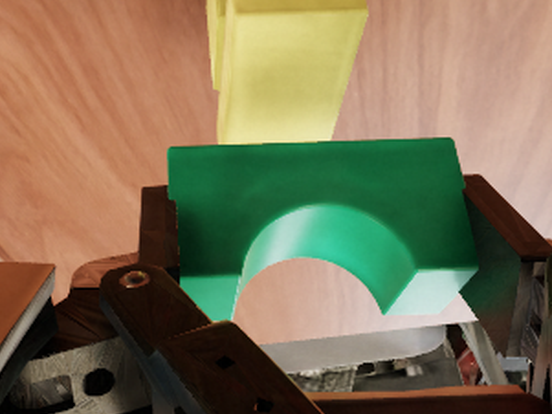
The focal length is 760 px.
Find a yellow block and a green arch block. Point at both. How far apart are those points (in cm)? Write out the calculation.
Yellow block: at (290, 94), depth ≈ 18.3 cm
Green arch block: at (301, 187), depth ≈ 15.5 cm
Offset across the image ≈ 2.2 cm
Depth offset = 18.3 - 15.5 = 2.8 cm
Straight-line distance = sqrt(offset across the image^2 + depth offset^2) = sqrt(2.2^2 + 2.8^2) = 3.6 cm
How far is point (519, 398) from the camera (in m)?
0.097
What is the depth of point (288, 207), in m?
0.153
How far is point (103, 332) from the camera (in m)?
0.118
